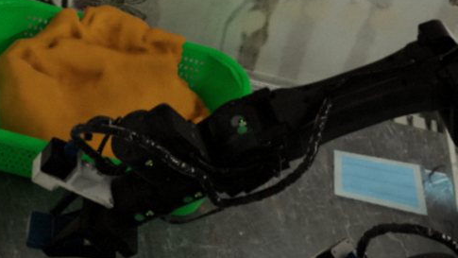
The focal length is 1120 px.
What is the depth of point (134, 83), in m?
1.50
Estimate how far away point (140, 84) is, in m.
1.50
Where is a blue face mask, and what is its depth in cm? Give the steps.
Pixel: (381, 182)
Edges: (334, 174), (423, 190)
Apparent size = √((423 - 334)² + (190 - 174)²) = 90 px
Actual size ≈ 13.1 cm
Distance from the camera = focal length · actual size / apparent size = 1120 · 13.1 / 90 = 163.0 cm
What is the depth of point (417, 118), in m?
1.72
